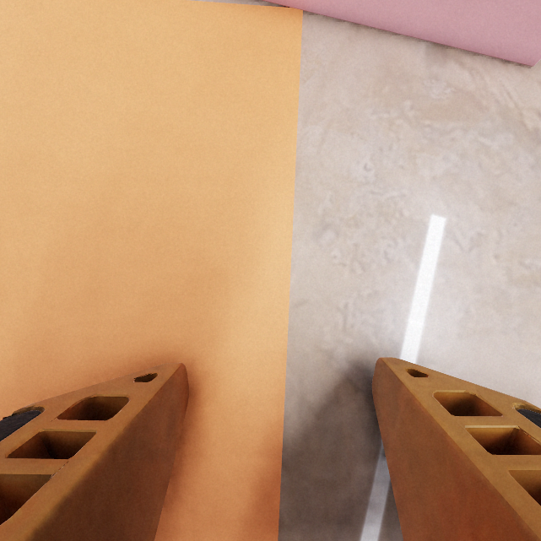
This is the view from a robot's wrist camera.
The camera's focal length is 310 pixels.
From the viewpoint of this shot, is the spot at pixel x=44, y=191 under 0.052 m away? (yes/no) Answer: no
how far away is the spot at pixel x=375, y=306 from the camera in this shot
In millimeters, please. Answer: about 103 mm
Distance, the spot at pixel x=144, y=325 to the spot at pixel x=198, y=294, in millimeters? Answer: about 20 mm
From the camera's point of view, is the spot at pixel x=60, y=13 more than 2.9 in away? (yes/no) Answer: yes
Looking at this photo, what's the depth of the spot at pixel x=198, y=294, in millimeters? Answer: about 104 mm
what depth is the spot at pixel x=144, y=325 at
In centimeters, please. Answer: about 10.3 cm
